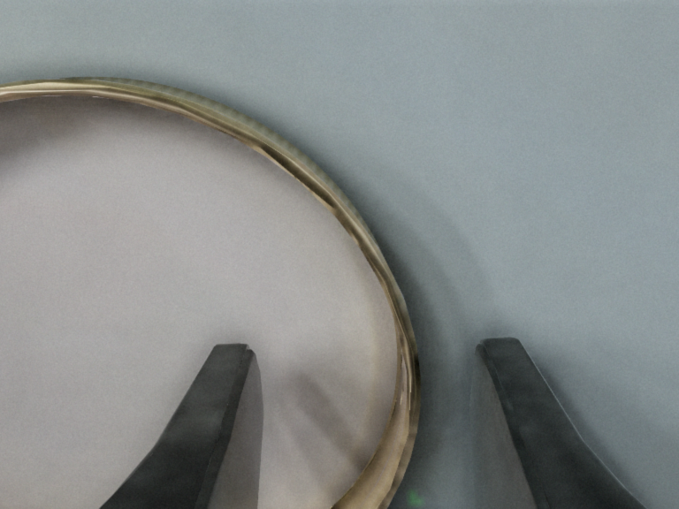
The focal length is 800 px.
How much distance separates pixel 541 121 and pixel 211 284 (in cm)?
5.0

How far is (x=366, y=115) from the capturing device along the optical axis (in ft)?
0.348

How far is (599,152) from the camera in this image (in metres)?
0.107

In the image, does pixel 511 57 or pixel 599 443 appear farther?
pixel 599 443

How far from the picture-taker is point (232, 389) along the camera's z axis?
95mm

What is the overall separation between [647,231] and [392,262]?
1.40 inches

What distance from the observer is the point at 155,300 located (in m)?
0.115

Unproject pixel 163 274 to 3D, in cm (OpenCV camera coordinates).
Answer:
(-2.5, 0.3, 11.4)

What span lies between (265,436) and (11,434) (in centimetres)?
3.9

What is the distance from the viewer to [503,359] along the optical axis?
10.1 centimetres

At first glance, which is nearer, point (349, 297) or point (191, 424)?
point (191, 424)

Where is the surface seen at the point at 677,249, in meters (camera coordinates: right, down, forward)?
(0.047, -0.001, 0.112)

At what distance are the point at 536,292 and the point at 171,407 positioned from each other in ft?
0.187

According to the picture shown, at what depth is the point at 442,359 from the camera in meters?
0.120

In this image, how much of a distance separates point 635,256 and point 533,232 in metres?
0.015

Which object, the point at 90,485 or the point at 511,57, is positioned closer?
the point at 511,57

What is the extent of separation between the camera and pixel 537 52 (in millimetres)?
102

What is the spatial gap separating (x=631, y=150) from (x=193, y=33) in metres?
0.059

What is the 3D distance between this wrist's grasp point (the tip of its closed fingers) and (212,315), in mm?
26

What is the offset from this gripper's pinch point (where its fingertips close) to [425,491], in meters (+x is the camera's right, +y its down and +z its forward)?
(0.010, 0.015, 0.015)

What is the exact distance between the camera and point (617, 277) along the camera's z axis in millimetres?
114

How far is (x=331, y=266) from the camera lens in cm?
11.2

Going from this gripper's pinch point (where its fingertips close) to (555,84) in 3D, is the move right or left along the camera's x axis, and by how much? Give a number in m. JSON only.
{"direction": "right", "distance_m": 0.024}

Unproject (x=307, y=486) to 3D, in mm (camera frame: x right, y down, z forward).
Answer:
(-5, 37, 127)
